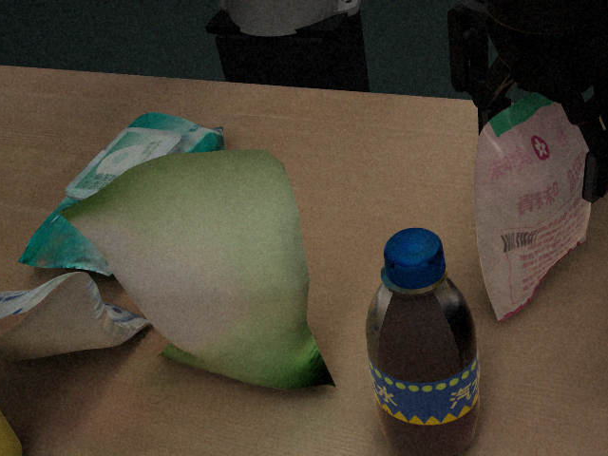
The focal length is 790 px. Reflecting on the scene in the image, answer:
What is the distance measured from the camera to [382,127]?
30.08 inches

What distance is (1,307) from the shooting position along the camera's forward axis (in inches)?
19.75

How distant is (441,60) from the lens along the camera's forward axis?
2263mm

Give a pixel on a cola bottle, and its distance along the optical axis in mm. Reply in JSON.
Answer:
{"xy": [408, 335], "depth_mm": 406}

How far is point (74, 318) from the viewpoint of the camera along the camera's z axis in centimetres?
52.6

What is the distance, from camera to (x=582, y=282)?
1.875 ft

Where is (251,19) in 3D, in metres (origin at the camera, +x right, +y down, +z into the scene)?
(-0.063, -0.248, 0.943)

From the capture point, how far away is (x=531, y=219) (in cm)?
49.5

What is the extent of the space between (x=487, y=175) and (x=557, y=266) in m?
0.143

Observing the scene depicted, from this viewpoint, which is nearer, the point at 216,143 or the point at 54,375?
the point at 54,375

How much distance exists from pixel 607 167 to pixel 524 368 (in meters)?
0.146

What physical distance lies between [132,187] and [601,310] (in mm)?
331

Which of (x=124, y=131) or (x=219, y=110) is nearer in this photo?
(x=124, y=131)

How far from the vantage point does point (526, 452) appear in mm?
475

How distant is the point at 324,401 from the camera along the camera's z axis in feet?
1.735

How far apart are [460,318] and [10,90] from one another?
28.20 inches

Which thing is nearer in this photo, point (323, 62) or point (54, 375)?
point (54, 375)

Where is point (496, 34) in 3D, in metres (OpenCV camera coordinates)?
(0.115, -0.116, 0.470)
